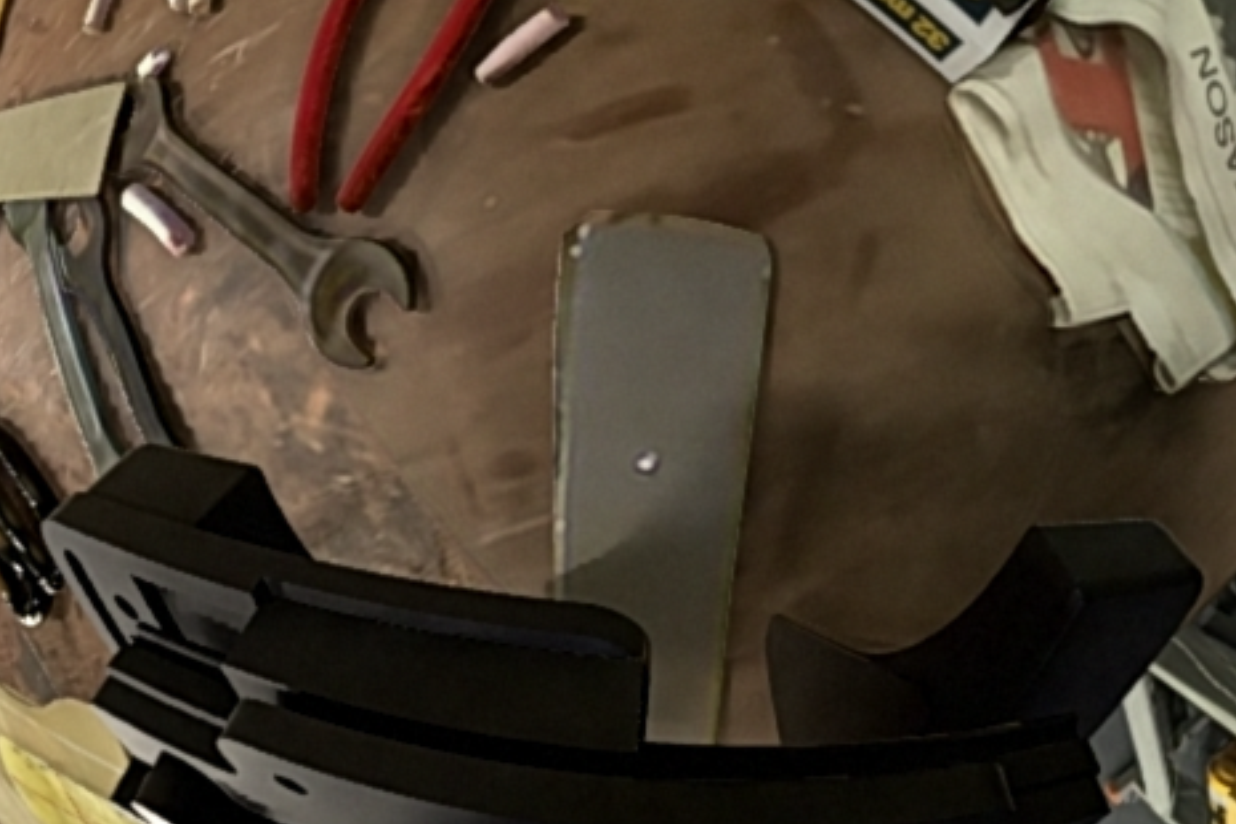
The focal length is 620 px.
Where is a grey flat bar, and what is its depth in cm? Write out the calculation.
Pixel: (641, 341)
Opposite edges: (552, 466), (743, 487)
Span in the image = √((743 - 552)² + (487 - 466)²) = 192 px
Actual span ≈ 5.0 cm
Depth = focal length · actual span / span in the image = 620 · 5.0 / 192 = 16.1 cm
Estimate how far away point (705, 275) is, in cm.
15.4
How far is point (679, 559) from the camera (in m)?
0.16
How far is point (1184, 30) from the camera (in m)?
0.13
